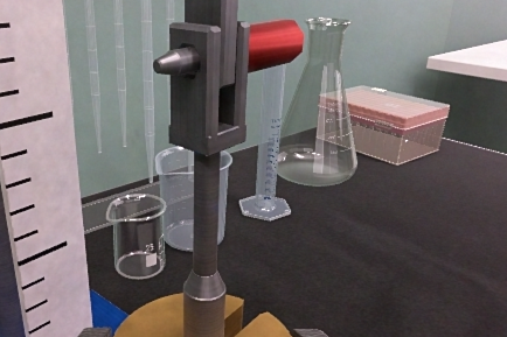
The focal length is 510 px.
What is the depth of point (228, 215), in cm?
42.7
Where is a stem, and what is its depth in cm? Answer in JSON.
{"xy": [196, 99], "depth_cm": 10.3}
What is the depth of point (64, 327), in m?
0.20
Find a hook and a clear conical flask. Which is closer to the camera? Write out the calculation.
Hook: pixel (203, 5), depth ≈ 9.9 cm
Clear conical flask: pixel (324, 154), depth ≈ 45.9 cm
Comparison: 9.9 < 45.9
Closer: hook
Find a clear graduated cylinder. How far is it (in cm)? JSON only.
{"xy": [270, 147], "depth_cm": 40.5}
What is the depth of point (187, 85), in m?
0.10
